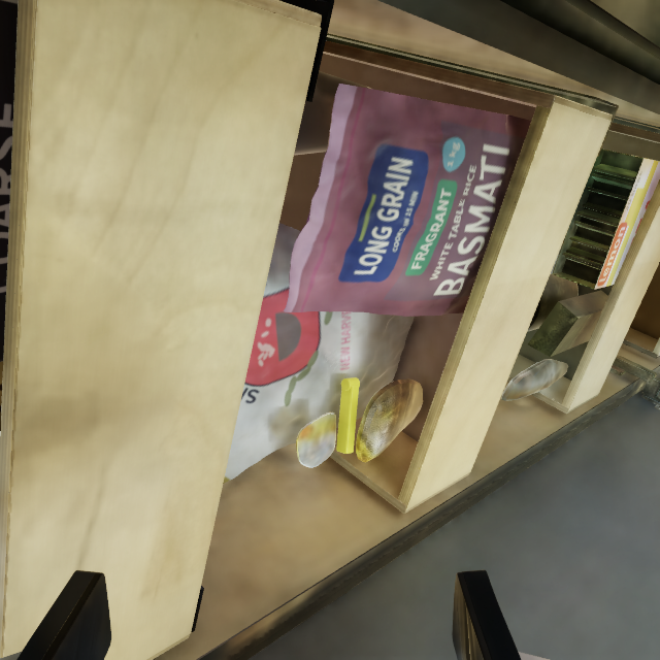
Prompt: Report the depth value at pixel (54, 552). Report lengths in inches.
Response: 9.8 inches

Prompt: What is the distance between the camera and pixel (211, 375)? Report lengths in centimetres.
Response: 27.2 centimetres

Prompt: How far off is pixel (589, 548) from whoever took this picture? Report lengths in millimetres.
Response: 567 millimetres

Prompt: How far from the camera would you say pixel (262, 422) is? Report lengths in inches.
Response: 20.0 inches

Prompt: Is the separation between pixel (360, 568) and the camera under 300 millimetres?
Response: no

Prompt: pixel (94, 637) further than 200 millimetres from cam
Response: no

